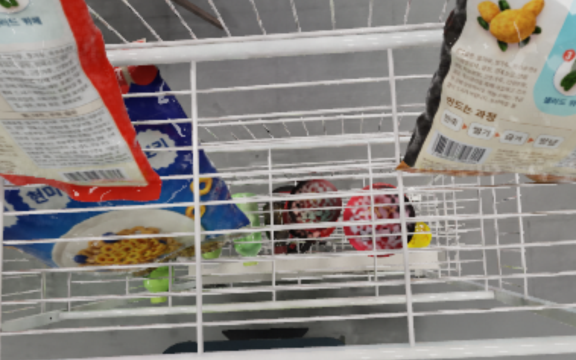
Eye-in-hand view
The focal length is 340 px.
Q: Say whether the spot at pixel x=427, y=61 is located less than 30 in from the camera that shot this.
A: no
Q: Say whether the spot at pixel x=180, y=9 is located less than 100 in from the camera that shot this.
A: yes
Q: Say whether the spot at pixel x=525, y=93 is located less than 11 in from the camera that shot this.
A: yes
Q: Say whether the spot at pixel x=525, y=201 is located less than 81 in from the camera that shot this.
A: yes
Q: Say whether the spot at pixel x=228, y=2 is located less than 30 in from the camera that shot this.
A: no
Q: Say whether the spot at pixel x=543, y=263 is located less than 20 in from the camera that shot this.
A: no
